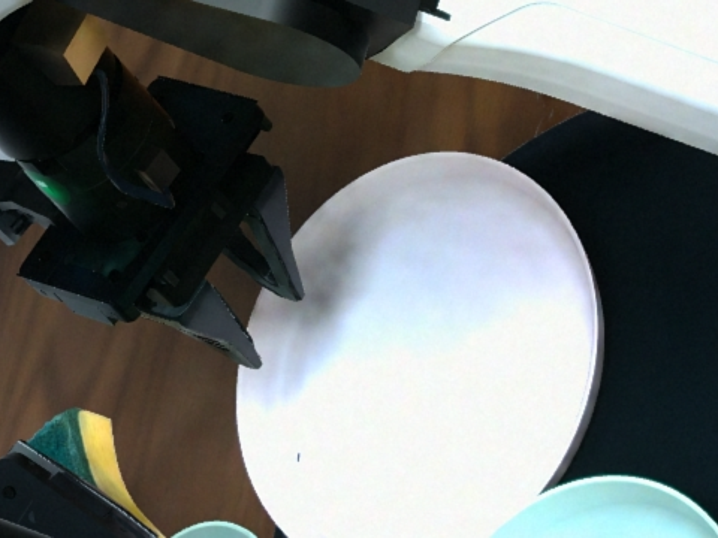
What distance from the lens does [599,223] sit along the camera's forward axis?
4.712 feet

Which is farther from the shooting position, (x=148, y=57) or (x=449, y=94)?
(x=148, y=57)

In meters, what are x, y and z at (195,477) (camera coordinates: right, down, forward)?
(-0.075, 0.096, 1.567)

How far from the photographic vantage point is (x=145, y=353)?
5.333ft

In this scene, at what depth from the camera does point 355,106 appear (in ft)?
5.19

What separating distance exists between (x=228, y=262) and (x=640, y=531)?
32.6 cm

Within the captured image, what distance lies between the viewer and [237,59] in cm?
104.5

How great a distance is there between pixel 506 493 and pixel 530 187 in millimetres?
129

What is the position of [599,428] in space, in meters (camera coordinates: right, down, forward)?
(0.098, 0.065, 1.394)

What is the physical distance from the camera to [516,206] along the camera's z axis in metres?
1.45

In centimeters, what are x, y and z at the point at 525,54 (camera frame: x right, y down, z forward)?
(5.1, -6.5, 103.3)

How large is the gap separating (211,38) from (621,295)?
0.42 metres

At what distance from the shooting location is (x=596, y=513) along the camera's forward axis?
136.8 cm

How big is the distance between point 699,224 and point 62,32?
296 mm

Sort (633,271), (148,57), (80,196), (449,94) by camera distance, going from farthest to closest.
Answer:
(148,57) > (449,94) > (633,271) > (80,196)

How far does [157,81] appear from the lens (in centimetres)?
137.7

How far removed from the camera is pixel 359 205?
148.8 centimetres

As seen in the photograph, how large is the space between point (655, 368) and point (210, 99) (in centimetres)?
21.2

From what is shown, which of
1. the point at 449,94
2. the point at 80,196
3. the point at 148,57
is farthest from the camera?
the point at 148,57

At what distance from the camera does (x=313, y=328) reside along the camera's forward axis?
1497mm

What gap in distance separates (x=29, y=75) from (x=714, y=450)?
1.020 feet

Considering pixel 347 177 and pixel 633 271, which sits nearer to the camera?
pixel 633 271

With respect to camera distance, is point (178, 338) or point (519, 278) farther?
point (178, 338)
